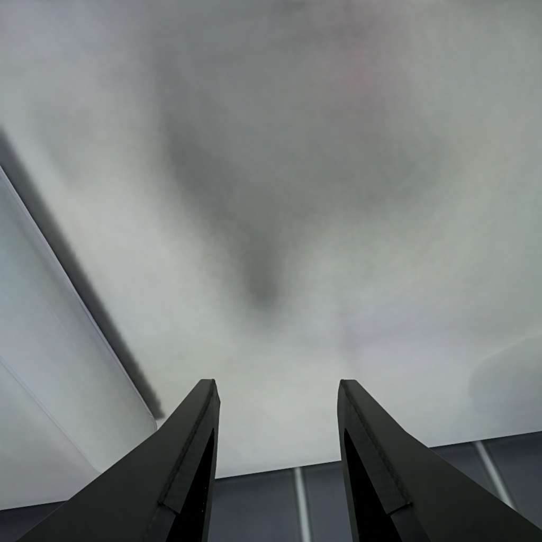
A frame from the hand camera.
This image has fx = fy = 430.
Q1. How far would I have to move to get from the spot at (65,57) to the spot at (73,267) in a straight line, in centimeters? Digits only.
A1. 10.6

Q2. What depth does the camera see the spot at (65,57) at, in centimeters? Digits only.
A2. 17.0

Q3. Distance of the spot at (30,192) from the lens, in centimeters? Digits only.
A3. 20.5

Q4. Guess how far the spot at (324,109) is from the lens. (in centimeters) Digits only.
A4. 18.8

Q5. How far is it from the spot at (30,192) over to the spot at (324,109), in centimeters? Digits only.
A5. 14.2

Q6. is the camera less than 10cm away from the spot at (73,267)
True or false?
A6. False

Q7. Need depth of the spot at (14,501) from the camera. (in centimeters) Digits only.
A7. 39.0

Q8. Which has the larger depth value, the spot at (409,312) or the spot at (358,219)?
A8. spot at (409,312)

